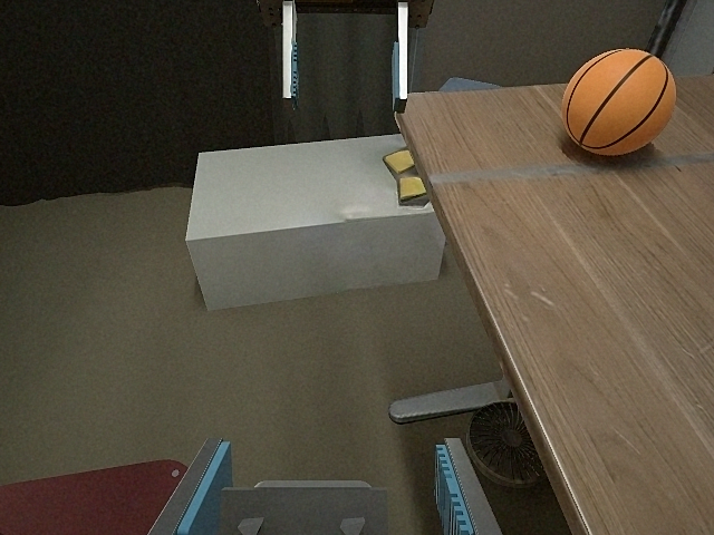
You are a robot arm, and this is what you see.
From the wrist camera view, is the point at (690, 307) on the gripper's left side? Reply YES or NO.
NO.
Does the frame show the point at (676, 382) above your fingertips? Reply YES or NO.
YES.
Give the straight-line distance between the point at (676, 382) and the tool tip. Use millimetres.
Estimated at 337 mm.
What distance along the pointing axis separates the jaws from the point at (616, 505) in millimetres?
128 mm ahead.
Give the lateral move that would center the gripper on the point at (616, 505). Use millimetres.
Roughly 180 mm right for the point at (616, 505).
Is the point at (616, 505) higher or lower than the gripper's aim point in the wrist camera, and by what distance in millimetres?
That's 109 mm down, gripper frame.
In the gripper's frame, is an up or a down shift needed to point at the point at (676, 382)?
Go down.
